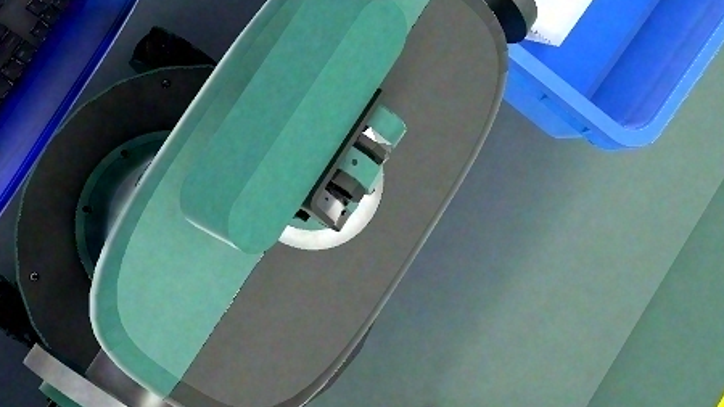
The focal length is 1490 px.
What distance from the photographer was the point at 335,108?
0.789 metres

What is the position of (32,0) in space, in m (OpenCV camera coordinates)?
(-0.343, -0.211, 1.568)

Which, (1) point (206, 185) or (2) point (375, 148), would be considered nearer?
(1) point (206, 185)

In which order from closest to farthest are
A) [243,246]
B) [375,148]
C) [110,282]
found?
[243,246] → [375,148] → [110,282]

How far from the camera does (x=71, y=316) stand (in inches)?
75.55

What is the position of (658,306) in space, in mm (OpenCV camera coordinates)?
(473, 164, 2371)

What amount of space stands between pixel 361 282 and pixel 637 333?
4.882ft

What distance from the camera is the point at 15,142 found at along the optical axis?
1.546 m

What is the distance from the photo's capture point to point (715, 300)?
2.392 metres

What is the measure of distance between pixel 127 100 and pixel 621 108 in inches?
25.01

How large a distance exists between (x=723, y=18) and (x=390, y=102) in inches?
34.00

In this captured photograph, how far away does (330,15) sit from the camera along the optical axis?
0.789 meters

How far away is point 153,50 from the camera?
2089mm

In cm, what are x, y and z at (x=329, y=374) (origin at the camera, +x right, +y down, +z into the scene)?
(-2.1, 10.8, 94.7)

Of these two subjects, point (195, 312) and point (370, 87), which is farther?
point (195, 312)

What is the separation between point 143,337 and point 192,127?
133 mm

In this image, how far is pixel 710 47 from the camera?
1.704 m

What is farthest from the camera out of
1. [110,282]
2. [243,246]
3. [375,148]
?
[110,282]

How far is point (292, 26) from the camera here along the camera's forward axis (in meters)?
0.800

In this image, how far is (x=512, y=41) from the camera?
1092 millimetres

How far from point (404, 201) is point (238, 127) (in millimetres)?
199

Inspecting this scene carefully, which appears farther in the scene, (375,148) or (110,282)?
(110,282)

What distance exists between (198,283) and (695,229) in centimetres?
159.7
